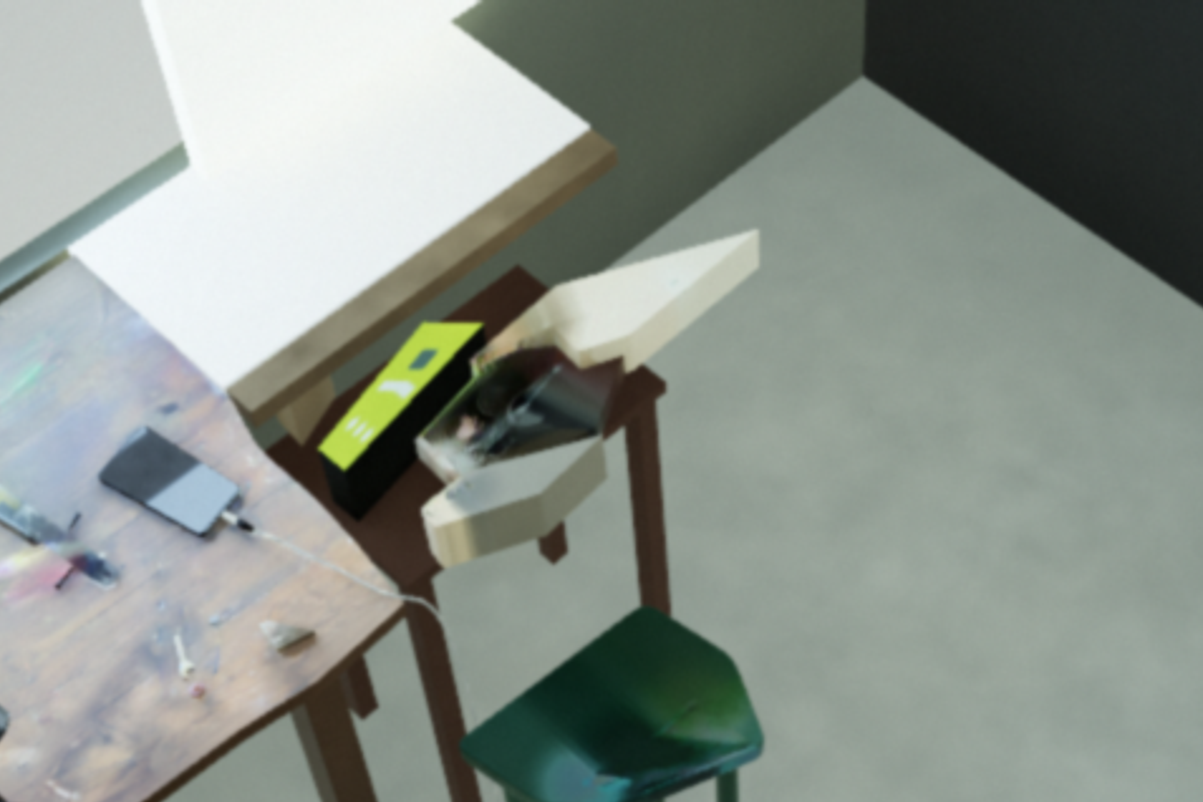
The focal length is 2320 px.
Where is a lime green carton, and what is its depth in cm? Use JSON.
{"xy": [356, 460], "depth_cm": 261.4}
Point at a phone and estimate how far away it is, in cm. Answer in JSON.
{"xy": [147, 460], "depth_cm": 256.9}
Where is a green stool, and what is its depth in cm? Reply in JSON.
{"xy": [646, 699], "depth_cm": 273.0}
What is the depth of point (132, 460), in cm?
256.9
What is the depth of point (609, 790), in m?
2.660
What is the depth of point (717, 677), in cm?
274.7
